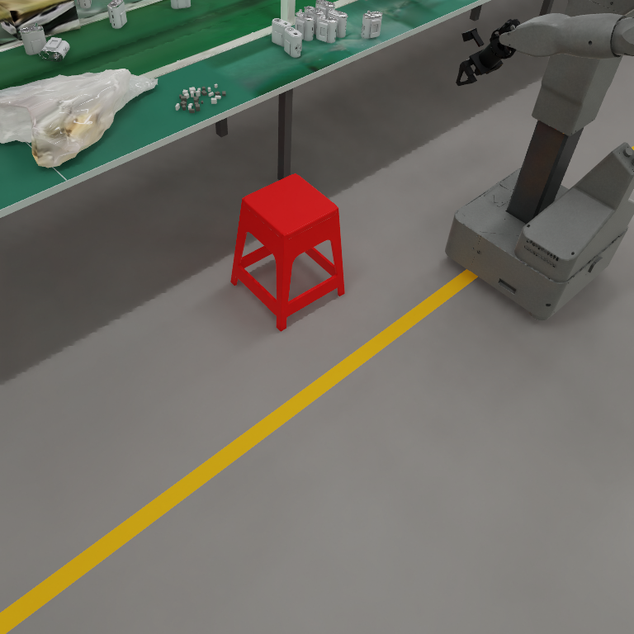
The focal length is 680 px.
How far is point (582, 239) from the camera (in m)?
2.282
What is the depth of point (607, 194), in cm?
226.0
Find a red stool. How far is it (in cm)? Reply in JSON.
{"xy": [283, 225], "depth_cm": 221.8}
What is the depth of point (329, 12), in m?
2.415
